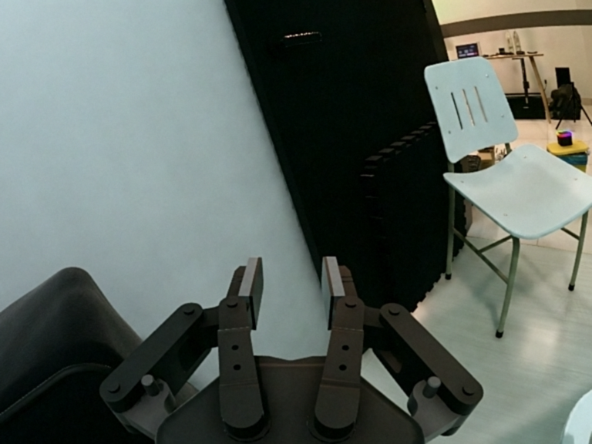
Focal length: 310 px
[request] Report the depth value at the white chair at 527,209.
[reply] 0.671 meters
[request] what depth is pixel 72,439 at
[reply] 0.126 meters
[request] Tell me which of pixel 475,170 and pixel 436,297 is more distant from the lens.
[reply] Pixel 475,170
